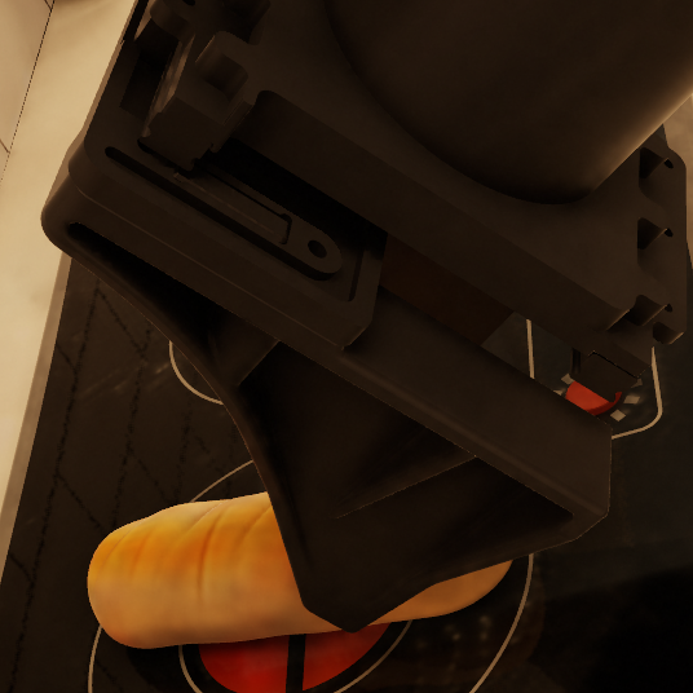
In this picture, how far from the camera is point x=653, y=617? Tell me briefly. Estimated at 346 mm.
How much farther into the scene does point x=30, y=603 lie than point x=348, y=245? Tell me briefly. Roughly 152 mm farther from the camera.
depth from camera for point x=582, y=276
Answer in a sentence. The depth is 273 mm.
